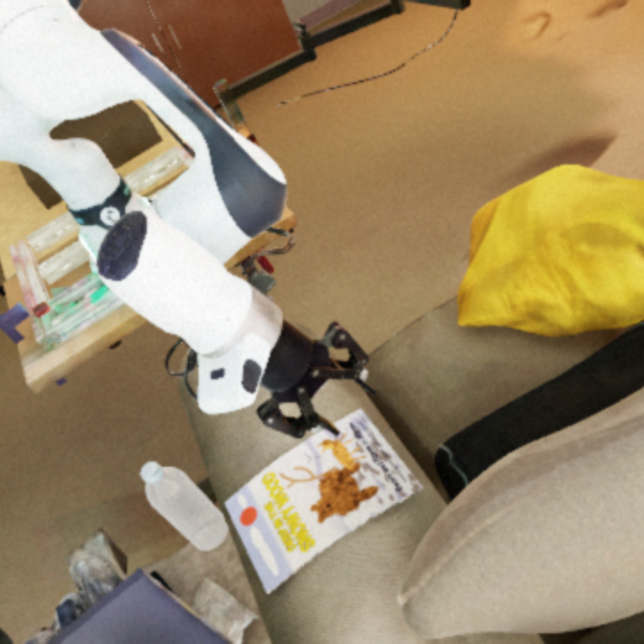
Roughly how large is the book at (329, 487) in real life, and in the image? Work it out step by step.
Real size ≈ 22.5 cm
Opposite edges: (244, 545), (389, 447)
Size in pixels = sqrt((389 - 244)^2 + (545 - 447)^2) = 175 px
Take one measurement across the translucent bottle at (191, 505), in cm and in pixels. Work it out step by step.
Real size ≈ 6.3 cm
Opposite edges: (171, 525), (203, 494)
Size in pixels = sqrt((203 - 171)^2 + (525 - 494)^2) = 45 px
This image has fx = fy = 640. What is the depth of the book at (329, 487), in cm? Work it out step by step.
Depth = focal length * real size / size in pixels = 640 * 22.5 / 175 = 82.3 cm
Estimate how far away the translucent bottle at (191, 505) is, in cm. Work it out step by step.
Depth = focal length * real size / size in pixels = 640 * 6.3 / 45 = 89.6 cm
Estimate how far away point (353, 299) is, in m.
2.265
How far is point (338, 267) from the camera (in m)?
2.418
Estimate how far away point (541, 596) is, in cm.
53.8
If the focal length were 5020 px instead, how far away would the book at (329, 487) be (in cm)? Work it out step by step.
Depth = focal length * real size / size in pixels = 5020 * 22.5 / 175 = 645.4 cm
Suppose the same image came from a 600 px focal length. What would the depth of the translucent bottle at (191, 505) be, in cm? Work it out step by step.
Depth = focal length * real size / size in pixels = 600 * 6.3 / 45 = 84.0 cm
